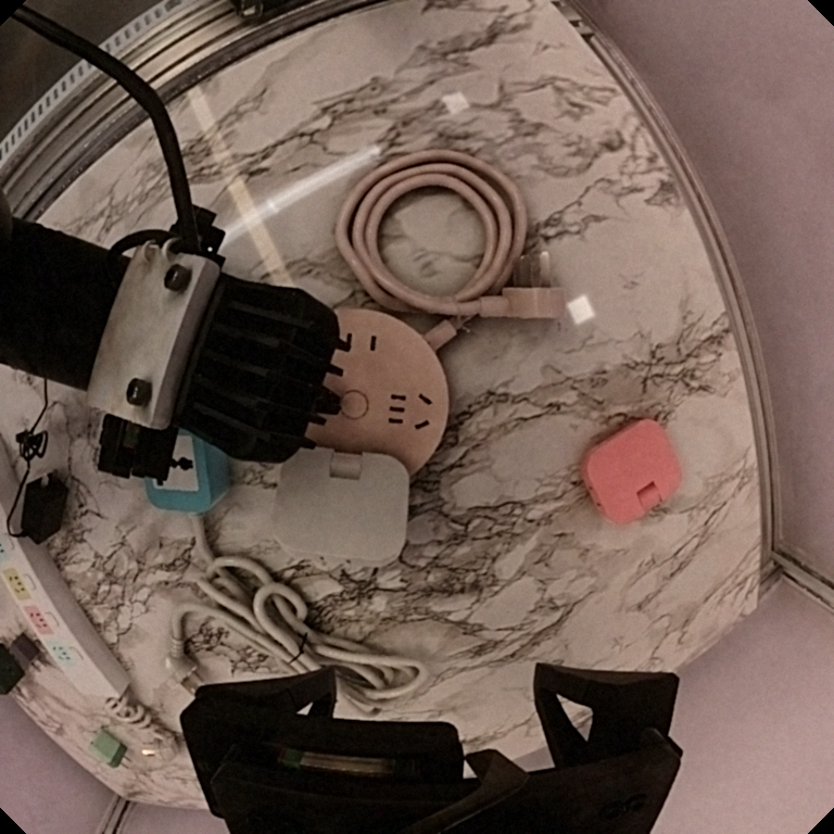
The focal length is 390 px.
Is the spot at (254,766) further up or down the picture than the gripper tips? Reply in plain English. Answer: In the picture, the spot at (254,766) appears further down.
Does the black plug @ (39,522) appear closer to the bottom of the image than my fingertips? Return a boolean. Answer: False.
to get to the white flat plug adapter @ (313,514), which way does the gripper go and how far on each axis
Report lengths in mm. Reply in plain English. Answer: It needs 57 mm to the left, 74 mm up and 25 mm forward.
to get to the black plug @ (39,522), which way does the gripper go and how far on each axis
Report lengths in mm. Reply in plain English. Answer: It needs 303 mm to the left, 40 mm up and 50 mm forward.
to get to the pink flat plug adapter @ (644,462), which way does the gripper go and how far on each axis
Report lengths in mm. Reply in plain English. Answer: It needs 143 mm to the right, 96 mm up and 75 mm forward.
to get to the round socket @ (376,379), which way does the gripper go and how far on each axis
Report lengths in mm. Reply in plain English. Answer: It needs 29 mm to the left, 142 mm up and 44 mm forward.
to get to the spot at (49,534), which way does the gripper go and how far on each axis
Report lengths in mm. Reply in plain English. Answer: It needs 316 mm to the left, 26 mm up and 70 mm forward.
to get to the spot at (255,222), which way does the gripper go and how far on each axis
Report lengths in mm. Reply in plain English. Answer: It needs 108 mm to the left, 243 mm up and 36 mm forward.
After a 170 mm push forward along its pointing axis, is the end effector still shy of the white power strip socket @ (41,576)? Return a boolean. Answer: False
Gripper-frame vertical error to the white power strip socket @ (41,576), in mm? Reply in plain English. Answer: In the end effector's frame, the vertical correction needed to align with the white power strip socket @ (41,576) is 18 mm down.
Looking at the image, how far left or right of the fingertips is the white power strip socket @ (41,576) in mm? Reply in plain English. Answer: About 346 mm to the left.
